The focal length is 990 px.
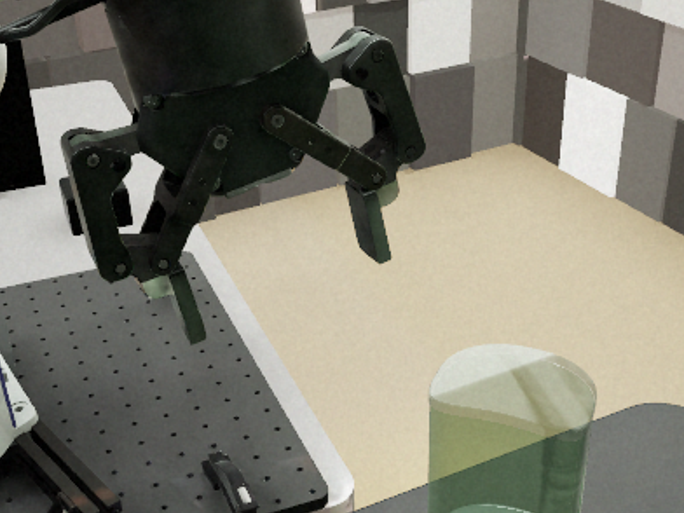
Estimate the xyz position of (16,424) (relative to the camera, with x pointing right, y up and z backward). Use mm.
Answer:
(-283, -147, -859)

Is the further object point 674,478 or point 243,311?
point 243,311

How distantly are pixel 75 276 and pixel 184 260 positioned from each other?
5.03 inches

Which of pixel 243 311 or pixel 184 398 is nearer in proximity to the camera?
pixel 184 398

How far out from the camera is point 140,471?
861 mm

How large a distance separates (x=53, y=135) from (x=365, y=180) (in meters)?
1.258

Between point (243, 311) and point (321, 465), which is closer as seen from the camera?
point (321, 465)

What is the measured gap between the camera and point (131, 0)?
35.4 cm

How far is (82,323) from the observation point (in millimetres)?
1072

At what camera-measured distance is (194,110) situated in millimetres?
392

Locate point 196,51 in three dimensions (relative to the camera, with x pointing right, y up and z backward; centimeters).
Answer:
(-5.3, 7.4, -35.9)

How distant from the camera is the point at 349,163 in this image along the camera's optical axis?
1.400ft

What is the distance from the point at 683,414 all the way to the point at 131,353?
1.779 feet

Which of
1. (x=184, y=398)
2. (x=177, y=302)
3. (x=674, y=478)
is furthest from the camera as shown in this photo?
(x=184, y=398)

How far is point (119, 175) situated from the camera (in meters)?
0.387

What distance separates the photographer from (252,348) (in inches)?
41.25

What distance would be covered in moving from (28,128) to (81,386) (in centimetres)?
51.5

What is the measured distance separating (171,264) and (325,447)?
525 mm

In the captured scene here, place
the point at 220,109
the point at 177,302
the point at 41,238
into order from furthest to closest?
the point at 41,238 → the point at 177,302 → the point at 220,109

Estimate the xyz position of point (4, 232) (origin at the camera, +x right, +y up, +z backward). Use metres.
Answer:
(-0.442, 0.031, -1.291)

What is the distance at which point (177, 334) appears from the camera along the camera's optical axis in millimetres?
1051

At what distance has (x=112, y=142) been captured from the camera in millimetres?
390

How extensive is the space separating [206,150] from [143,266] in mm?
57
